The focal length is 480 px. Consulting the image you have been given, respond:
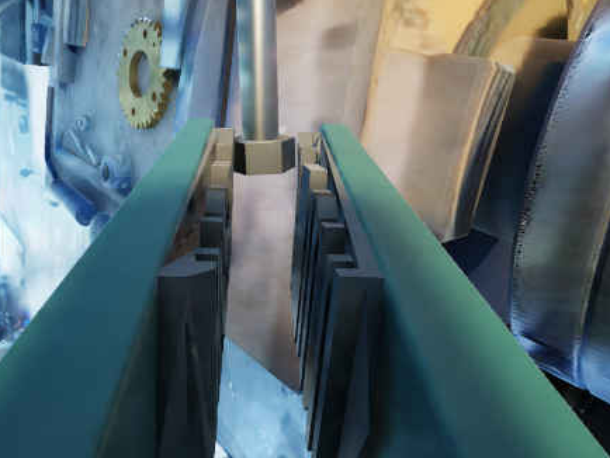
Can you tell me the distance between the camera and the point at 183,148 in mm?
60

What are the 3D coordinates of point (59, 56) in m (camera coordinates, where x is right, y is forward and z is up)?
(-0.228, 0.417, 0.160)

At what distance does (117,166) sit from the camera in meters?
0.35

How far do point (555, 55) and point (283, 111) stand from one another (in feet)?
0.46

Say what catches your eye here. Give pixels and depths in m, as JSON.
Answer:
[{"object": "brass metal gear", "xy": [138, 117], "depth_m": 0.334}, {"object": "metal bolt", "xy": [259, 54], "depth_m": 0.069}]

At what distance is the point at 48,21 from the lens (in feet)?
1.47

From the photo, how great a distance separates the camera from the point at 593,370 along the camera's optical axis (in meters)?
0.21

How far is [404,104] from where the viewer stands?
222 millimetres

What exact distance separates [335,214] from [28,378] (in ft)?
0.10

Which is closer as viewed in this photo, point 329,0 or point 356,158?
point 356,158

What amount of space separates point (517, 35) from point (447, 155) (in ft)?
0.39

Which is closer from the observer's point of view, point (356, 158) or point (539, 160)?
point (356, 158)

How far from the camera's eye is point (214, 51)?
10.15 inches

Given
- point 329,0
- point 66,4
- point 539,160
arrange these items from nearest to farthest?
point 539,160
point 329,0
point 66,4

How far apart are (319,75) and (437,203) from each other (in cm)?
7.9

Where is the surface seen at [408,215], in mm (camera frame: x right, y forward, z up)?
(10, 47, 1)

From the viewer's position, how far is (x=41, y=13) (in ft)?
1.44

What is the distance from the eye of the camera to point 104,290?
3.3cm
